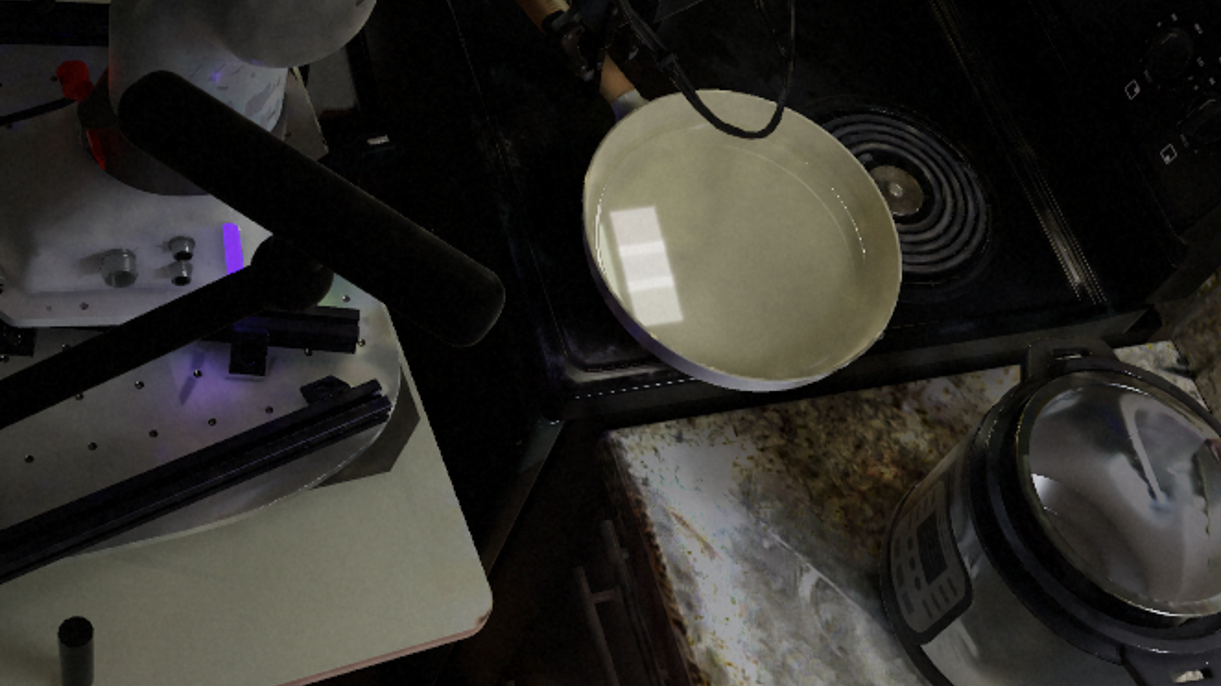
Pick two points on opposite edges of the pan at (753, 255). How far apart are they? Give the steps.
Physical span ≈ 28.6 cm
Edges: (583, 198), (899, 289)
Span in pixels = √((899 − 583)² + (289 − 198)²) = 329 px
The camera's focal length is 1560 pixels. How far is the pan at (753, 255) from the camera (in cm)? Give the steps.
Depth = focal length × physical span / span in pixels = 1560 × 28.6 / 329 = 135.6 cm
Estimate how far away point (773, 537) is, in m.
1.305
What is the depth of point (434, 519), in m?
1.126
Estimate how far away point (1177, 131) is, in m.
1.372
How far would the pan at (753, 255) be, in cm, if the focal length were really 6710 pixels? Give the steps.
Depth = focal length × physical span / span in pixels = 6710 × 28.6 / 329 = 583.3 cm
